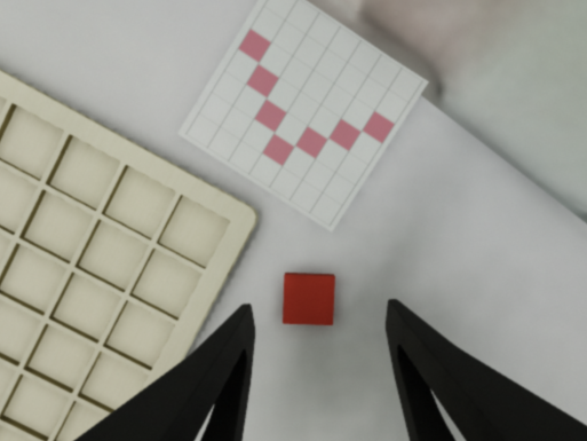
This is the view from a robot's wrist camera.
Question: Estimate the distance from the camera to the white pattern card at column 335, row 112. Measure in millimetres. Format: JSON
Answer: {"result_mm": 147}

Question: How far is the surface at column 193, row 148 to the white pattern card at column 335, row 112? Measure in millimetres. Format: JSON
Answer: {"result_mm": 73}

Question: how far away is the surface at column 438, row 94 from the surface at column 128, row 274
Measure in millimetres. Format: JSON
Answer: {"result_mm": 184}

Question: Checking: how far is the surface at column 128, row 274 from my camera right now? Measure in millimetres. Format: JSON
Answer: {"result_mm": 152}

